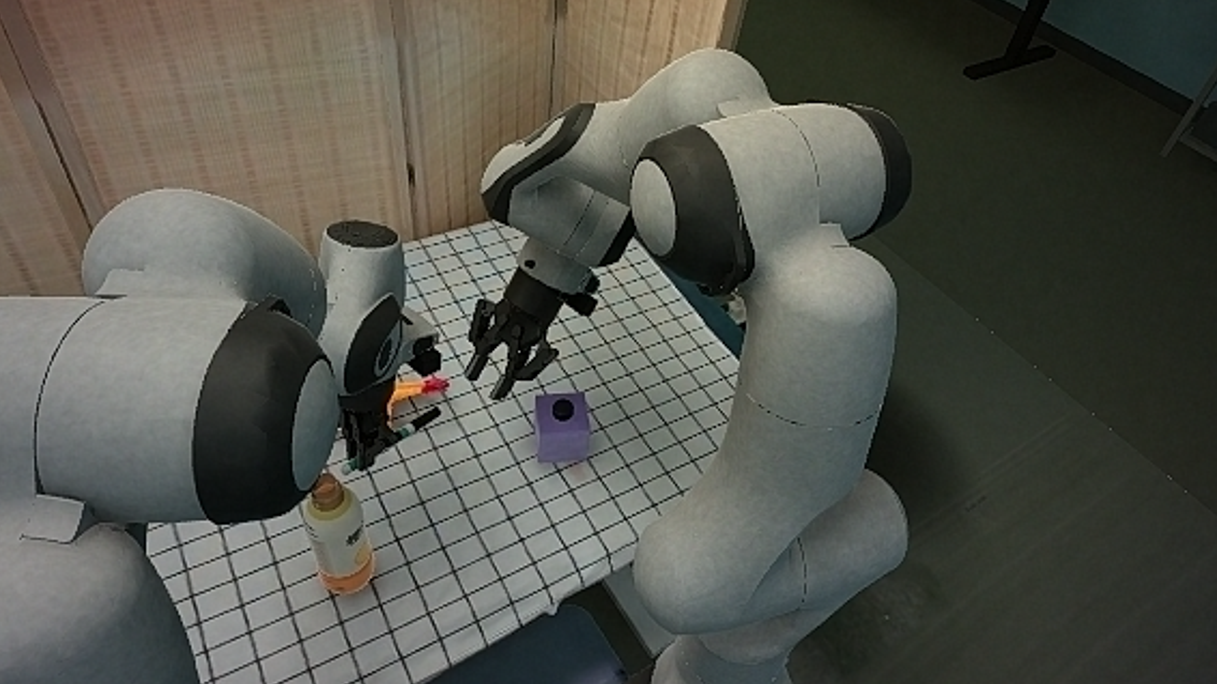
**Question:** Tell me which of the purple cube seen at (564, 439) and the orange juice bottle seen at (342, 508) sits nearer to the lens.
(A) the orange juice bottle
(B) the purple cube
**Answer:** (A) the orange juice bottle

**Question:** Judging by the image, how wide do you think the purple cube seen at (564, 439) is?
(A) 0.13 m
(B) 0.22 m
(C) 0.39 m
(D) 0.07 m
**Answer:** (D) 0.07 m

